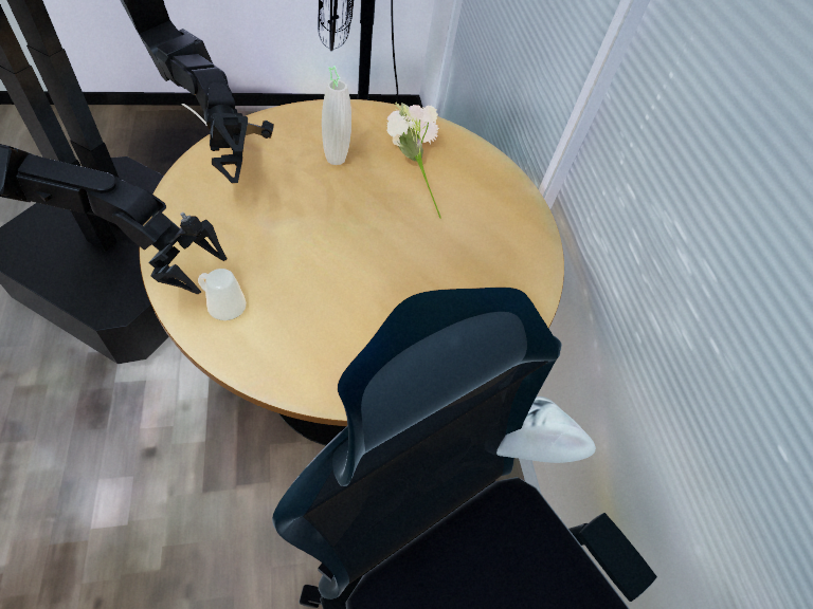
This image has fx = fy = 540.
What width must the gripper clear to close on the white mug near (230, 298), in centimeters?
6.9 cm
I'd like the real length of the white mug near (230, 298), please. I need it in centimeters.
10.8 cm
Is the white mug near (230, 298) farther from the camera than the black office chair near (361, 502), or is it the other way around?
the white mug
